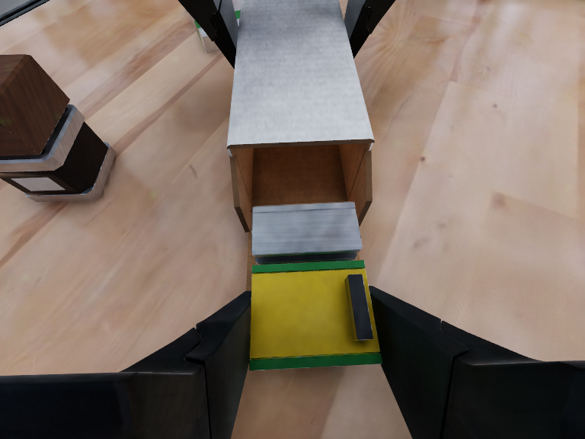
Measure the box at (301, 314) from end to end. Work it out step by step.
Real size ≈ 4.2 cm
Opposite edges: (250, 317), (373, 312)
Size in the image = √((373 − 250)² + (317 − 312)²) = 123 px
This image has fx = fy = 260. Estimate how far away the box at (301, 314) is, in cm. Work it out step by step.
Depth = focal length × real size ÷ size in the image = 260 × 4.2 ÷ 123 = 8.9 cm
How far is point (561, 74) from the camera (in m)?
0.212
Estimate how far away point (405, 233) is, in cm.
14.7
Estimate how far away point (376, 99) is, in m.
0.200
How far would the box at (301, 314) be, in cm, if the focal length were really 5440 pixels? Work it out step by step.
Depth = focal length × real size ÷ size in the image = 5440 × 4.2 ÷ 123 = 185.8 cm
